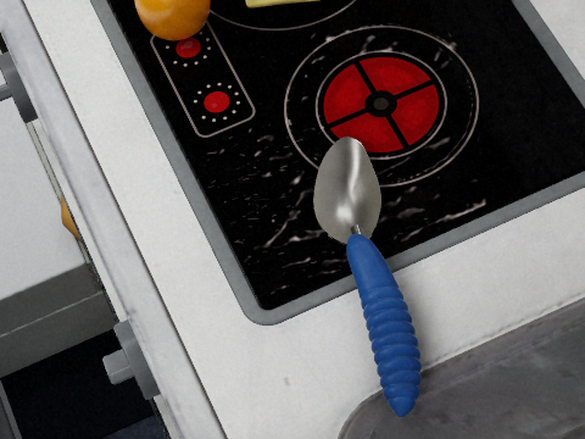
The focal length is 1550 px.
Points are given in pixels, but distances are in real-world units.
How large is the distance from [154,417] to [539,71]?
0.87 m

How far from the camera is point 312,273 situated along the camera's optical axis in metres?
0.72

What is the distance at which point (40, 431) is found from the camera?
1553 millimetres

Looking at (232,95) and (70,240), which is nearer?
(232,95)

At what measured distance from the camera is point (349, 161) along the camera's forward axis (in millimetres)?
744

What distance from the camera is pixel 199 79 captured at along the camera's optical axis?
78.2 cm

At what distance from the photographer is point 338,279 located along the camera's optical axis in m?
0.72

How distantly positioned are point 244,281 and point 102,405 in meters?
0.87

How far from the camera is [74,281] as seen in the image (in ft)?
4.92

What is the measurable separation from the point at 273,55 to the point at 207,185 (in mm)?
82

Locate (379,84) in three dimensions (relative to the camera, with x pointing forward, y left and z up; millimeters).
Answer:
(770, -43, 67)

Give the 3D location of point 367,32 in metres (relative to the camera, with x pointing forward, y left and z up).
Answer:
(0.787, -0.038, 0.095)

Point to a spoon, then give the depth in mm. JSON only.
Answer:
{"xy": [340, 193], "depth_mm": 738}

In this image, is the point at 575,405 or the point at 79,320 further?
the point at 79,320

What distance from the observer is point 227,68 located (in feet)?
2.57

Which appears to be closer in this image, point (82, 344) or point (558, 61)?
point (558, 61)

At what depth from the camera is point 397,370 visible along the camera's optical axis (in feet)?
2.22

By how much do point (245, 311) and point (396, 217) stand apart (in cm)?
8.5
